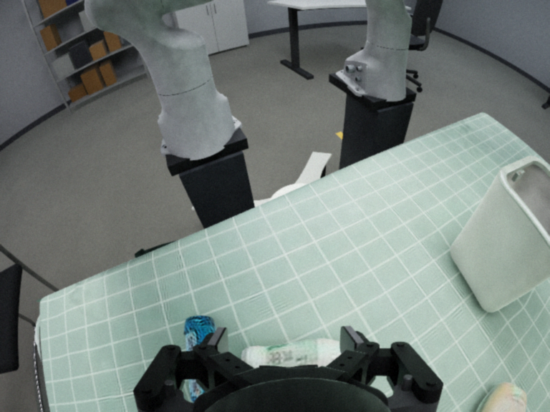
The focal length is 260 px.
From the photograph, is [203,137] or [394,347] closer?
[394,347]

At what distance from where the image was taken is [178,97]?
16.15 inches

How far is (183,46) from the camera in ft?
1.15

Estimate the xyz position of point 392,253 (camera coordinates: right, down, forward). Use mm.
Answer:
(174, 70, 360)

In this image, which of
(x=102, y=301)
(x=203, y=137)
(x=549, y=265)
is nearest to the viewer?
(x=549, y=265)

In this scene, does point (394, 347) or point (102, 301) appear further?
point (102, 301)

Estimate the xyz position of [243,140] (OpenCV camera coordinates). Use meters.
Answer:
(-0.065, -0.133, 0.524)

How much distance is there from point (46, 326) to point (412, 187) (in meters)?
0.71

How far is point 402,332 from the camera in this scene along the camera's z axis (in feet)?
0.94

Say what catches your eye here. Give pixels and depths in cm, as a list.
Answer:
- white bin (518, 220): 20.3 cm

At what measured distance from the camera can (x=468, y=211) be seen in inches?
15.42

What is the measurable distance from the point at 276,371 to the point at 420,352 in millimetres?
258

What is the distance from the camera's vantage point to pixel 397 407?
0.08 m

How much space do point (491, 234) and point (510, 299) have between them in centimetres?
9.4

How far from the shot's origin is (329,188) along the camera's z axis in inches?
17.78

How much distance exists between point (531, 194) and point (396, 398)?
0.40m

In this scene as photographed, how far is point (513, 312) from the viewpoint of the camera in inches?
10.41

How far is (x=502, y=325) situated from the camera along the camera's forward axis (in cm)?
25.8
